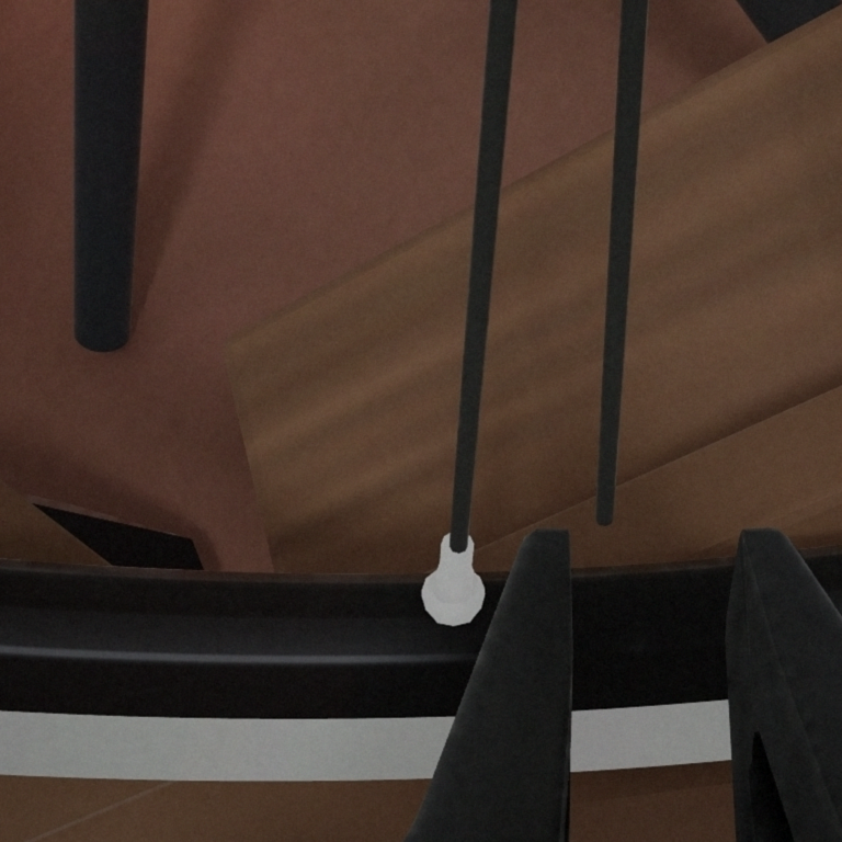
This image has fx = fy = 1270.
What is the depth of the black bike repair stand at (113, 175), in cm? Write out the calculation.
True size ~ 3.1 cm
Opposite edges: (73, 175), (138, 175)
Apparent size = 138 - 73 = 65 px
Depth = focal length * true size / apparent size = 1270 * 3.1 / 65 = 60.6 cm
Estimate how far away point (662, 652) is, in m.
0.139
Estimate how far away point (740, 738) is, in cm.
9.8
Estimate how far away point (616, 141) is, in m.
0.097
